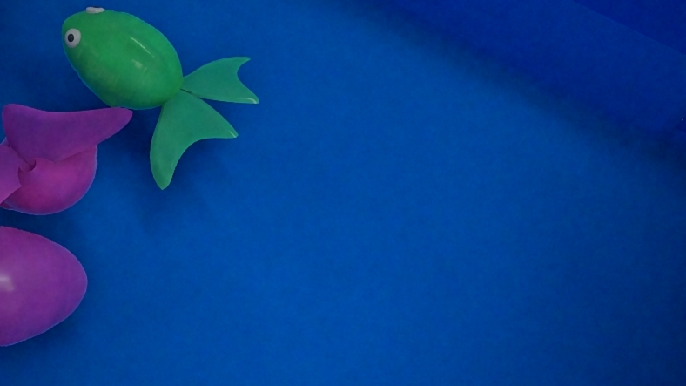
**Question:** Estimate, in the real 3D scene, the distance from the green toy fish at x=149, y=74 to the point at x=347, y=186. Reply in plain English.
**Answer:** The 3D distance between the green toy fish at x=149, y=74 and the point at x=347, y=186 comes to 5 centimeters.

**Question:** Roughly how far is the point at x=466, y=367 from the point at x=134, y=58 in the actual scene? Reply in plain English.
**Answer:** Taking depth into account, the point at x=466, y=367 and the point at x=134, y=58 are 9 centimeters apart.

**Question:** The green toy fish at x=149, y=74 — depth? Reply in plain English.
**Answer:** Relative to the camera, the green toy fish at x=149, y=74 sits at a depth of 13 centimeters.

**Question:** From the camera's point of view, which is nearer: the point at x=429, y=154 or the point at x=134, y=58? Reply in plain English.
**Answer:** Checking the point at x=429, y=154 against the point at x=134, y=58, the one with less depth is the point at x=134, y=58.

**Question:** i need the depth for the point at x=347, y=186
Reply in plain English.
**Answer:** The point at x=347, y=186 sits 16 centimeters from the camera.

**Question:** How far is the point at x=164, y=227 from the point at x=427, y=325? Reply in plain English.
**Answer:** The Euclidean distance from the point at x=164, y=227 to the point at x=427, y=325 measures 6 centimeters.

